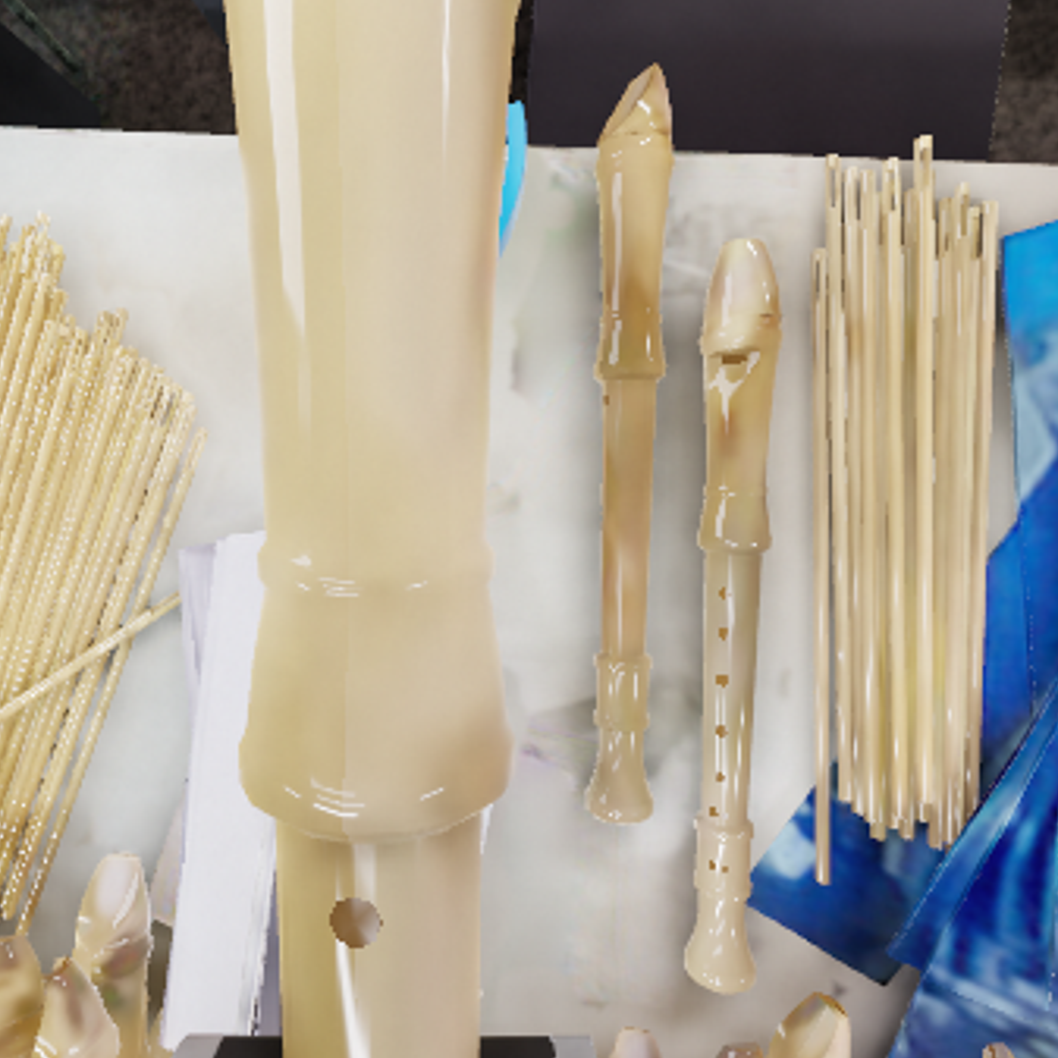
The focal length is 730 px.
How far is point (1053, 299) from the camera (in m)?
0.304
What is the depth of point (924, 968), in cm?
31.7
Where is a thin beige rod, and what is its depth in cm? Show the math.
Position in the image: (949, 676)
Edge pixels: (950, 843), (963, 182)
Span in the image = √((963 - 950)² + (843 - 182)²) = 661 px
Actual span ≈ 28.4 cm
Depth = focal length · actual span / span in the image = 730 · 28.4 / 661 = 31.4 cm
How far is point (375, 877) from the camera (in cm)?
7.1
